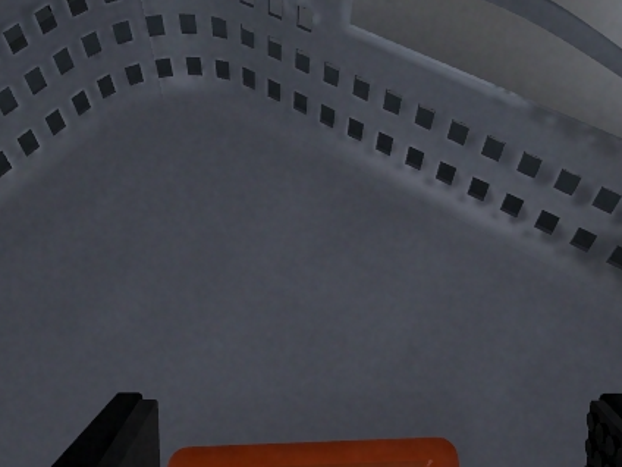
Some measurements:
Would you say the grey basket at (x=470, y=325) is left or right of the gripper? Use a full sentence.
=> Relative to my fingers, the grey basket at (x=470, y=325) is on my right.
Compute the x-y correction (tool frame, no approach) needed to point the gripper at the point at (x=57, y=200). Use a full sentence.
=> The alignment correction needed for the point at (x=57, y=200) in the gripper's own frame is 10.2 centimeters to the left and 2.8 centimeters up.
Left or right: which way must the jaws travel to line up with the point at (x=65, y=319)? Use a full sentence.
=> From the hand's current position, the point at (x=65, y=319) is to the left.
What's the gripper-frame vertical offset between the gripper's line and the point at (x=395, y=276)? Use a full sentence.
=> The gripper's vertical error to the point at (x=395, y=276), expressed in its own frame, is 0.6 centimeters up.
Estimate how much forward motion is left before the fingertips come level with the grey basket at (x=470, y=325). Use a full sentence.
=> Along the gripper's pointing direction, the grey basket at (x=470, y=325) lies ahead of the fingertips by 7.7 centimeters.
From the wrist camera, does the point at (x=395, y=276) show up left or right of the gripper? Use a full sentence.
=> To grasp the point at (x=395, y=276), the jaws have to slide right.
